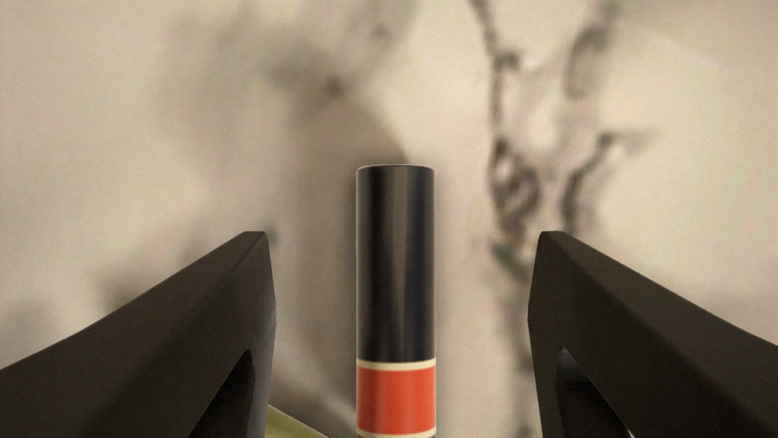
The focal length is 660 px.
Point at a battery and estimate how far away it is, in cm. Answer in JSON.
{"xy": [393, 214], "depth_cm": 11.2}
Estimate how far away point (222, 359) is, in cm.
6.1
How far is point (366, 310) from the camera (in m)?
0.113
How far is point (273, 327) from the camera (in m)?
0.086
